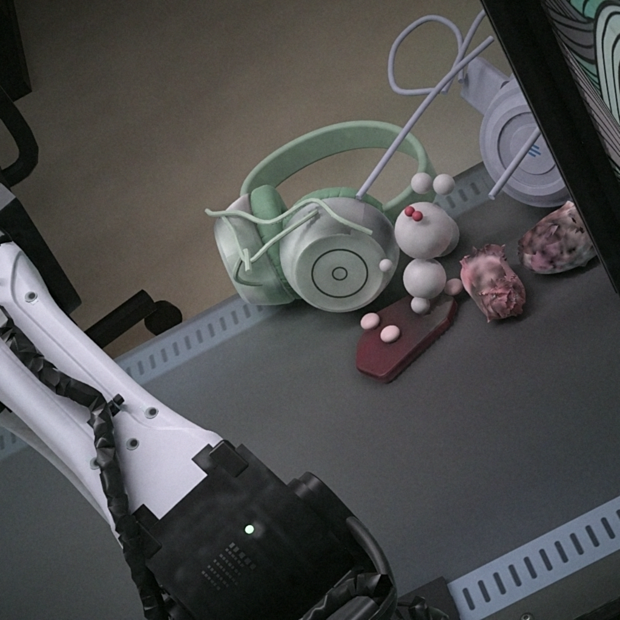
Question: How far is the dark red slab at x=385, y=341 to the lilac headset at x=507, y=132? A rough figure will do.
Answer: About 0.2 m

Question: Give the 3D distance separating the surface at x=499, y=116 and the surface at x=369, y=516. A rough figure will do.
Answer: About 0.3 m

Question: Depth estimate for the surface at x=369, y=516, please. A rough figure will do.
Answer: About 1.2 m

Question: Distance of the dark red slab at x=385, y=341 from the lens? A rough figure will do.
Answer: About 1.3 m

